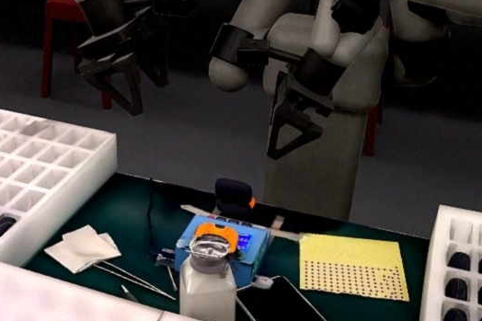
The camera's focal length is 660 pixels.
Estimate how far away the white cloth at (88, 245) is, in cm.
94.6
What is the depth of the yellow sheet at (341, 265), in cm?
88.2
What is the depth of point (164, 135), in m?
2.834
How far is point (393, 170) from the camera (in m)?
2.626
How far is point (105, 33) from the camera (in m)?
0.777
